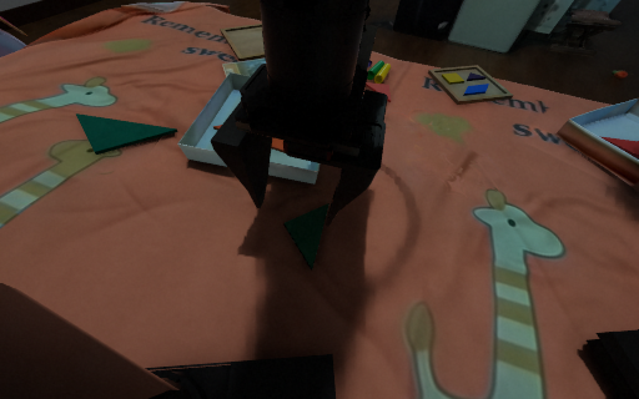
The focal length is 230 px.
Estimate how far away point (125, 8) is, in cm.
47.8
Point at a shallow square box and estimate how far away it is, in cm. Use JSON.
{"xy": [602, 151], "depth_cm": 31.4}
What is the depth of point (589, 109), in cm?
40.1
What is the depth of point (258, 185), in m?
0.202
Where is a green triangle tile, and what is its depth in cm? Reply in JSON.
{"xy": [310, 226], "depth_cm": 24.7}
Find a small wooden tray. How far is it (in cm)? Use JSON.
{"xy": [453, 92], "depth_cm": 40.4}
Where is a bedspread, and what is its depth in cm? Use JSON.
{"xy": [124, 74], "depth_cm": 37.8}
